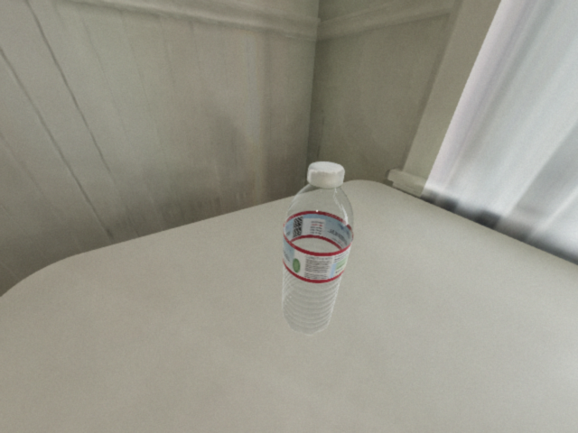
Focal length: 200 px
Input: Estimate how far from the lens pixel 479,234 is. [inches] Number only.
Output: 16.5
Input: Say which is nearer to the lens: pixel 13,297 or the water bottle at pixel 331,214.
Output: water bottle at pixel 331,214
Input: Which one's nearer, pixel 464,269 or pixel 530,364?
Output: pixel 530,364
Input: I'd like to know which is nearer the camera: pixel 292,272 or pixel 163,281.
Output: pixel 292,272
